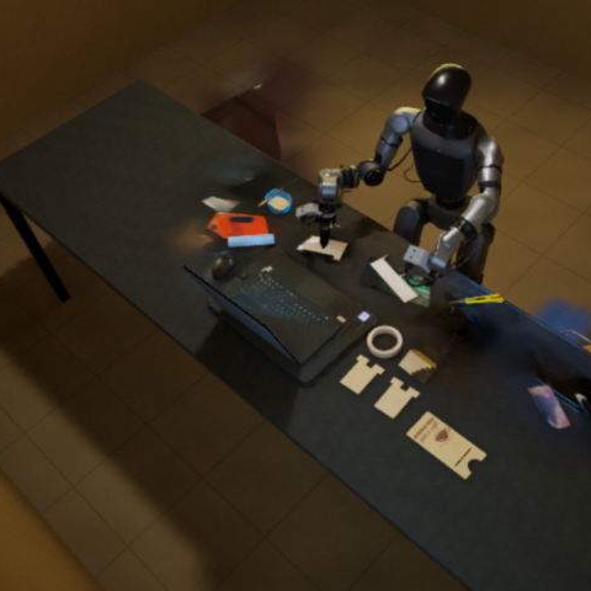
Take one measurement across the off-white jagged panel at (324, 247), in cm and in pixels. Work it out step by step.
True size: about 14.8 cm
Edges: (301, 242), (345, 252)
Apparent size = sqrt((345 - 301)^2 + (252 - 242)^2) = 45 px
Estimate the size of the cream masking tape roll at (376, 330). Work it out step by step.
True size: about 9.8 cm
Edges: (367, 342), (402, 342)
Apparent size = 402 - 367 = 35 px
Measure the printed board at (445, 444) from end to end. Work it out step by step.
True size: about 16.8 cm
Edges: (416, 422), (468, 461)
Apparent size = sqrt((468 - 416)^2 + (461 - 422)^2) = 65 px
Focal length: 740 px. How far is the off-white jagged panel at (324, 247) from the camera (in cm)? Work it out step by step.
Distance = focal length * true size / apparent size = 740 * 14.8 / 45 = 243.4 cm
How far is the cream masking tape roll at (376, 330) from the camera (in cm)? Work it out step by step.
Distance = focal length * true size / apparent size = 740 * 9.8 / 35 = 207.2 cm
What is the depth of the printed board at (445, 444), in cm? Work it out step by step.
Distance = focal length * true size / apparent size = 740 * 16.8 / 65 = 191.3 cm
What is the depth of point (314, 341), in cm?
207.0
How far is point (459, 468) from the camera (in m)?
1.838
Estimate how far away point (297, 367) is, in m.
2.034
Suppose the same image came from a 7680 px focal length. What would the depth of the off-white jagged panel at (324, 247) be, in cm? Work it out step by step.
Distance = focal length * true size / apparent size = 7680 * 14.8 / 45 = 2525.9 cm
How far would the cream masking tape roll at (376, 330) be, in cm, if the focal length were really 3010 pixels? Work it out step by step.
Distance = focal length * true size / apparent size = 3010 * 9.8 / 35 = 842.8 cm
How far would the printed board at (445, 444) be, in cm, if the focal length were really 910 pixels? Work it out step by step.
Distance = focal length * true size / apparent size = 910 * 16.8 / 65 = 235.2 cm
